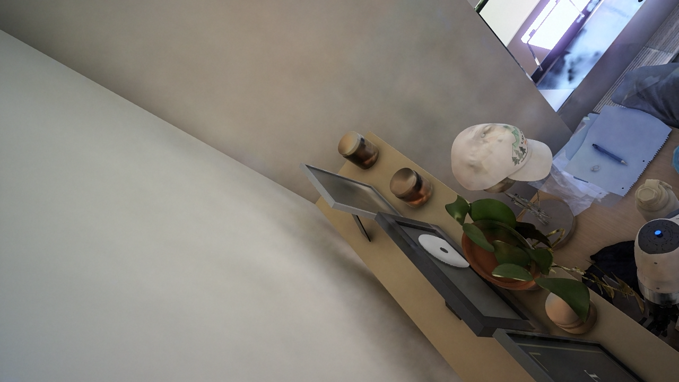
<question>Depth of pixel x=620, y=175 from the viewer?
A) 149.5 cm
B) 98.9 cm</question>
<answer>A</answer>
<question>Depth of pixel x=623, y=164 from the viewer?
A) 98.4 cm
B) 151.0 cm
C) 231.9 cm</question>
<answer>B</answer>
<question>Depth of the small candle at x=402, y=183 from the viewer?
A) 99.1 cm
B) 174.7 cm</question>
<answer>A</answer>
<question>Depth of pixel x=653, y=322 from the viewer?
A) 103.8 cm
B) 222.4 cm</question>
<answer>A</answer>
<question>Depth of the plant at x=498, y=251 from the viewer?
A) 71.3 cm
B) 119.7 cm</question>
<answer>A</answer>
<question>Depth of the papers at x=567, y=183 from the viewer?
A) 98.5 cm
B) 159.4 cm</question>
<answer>B</answer>
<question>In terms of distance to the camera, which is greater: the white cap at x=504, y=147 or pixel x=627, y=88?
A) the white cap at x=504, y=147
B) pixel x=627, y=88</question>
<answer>B</answer>
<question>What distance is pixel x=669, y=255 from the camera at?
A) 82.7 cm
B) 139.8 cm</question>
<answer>A</answer>
